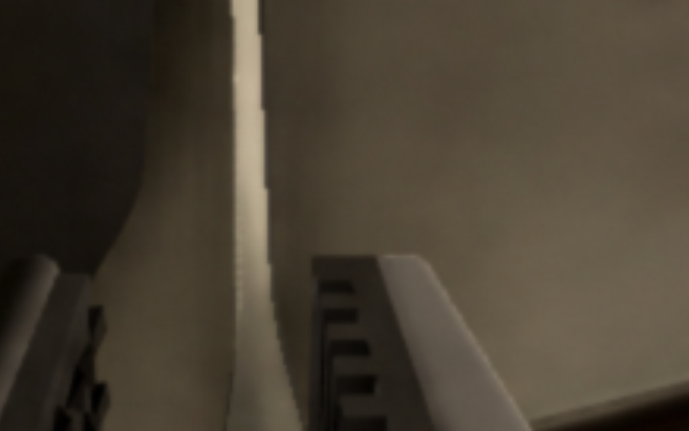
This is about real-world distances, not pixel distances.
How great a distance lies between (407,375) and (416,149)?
49 mm

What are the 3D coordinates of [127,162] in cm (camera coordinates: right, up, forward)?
(-1.9, 0.5, 9.1)

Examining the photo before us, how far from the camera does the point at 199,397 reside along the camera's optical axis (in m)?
0.122

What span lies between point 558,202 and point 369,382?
0.187 feet

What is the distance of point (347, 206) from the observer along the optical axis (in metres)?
0.103

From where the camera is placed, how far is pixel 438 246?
10.8 cm

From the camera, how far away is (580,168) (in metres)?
0.102

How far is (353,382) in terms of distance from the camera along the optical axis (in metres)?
0.052

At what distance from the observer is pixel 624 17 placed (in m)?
0.091

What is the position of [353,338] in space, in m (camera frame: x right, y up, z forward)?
(0.000, -0.007, 0.056)

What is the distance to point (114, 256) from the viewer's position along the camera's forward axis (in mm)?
106

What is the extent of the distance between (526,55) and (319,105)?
0.018m

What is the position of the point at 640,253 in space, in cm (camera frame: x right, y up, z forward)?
(3.0, -0.4, 11.1)

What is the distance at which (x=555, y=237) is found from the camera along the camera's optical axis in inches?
4.26

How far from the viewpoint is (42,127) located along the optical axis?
8.3cm
